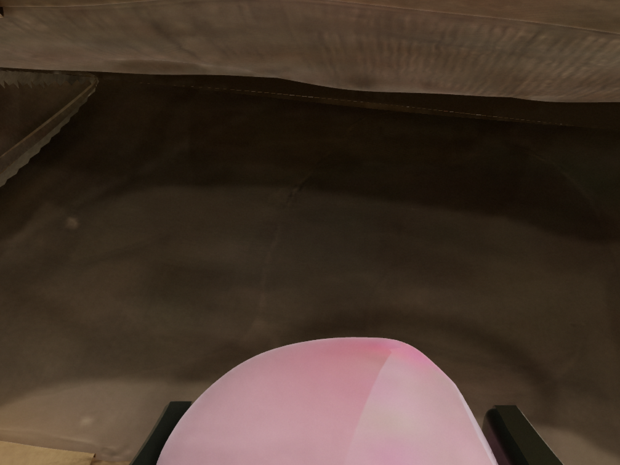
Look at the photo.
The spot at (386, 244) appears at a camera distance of 24.6 centimeters.
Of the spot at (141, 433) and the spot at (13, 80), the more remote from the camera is the spot at (13, 80).
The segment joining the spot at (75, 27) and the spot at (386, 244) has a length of 13.1 centimeters.
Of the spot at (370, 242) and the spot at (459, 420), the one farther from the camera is the spot at (370, 242).
